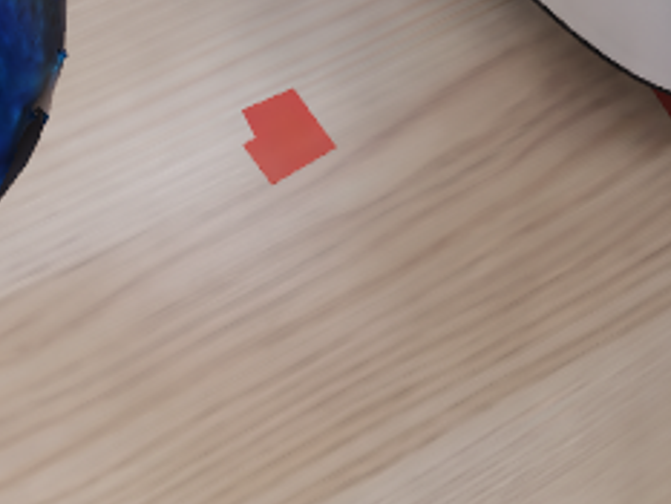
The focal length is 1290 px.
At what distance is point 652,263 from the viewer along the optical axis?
12.54 inches

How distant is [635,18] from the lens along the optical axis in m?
0.306

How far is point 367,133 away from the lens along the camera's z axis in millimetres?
324

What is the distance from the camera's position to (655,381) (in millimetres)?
308

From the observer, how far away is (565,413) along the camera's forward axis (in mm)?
303

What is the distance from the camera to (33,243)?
0.307 m

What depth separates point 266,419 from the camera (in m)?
0.297

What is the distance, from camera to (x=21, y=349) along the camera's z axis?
0.298 metres

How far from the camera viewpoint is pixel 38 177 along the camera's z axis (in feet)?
1.026
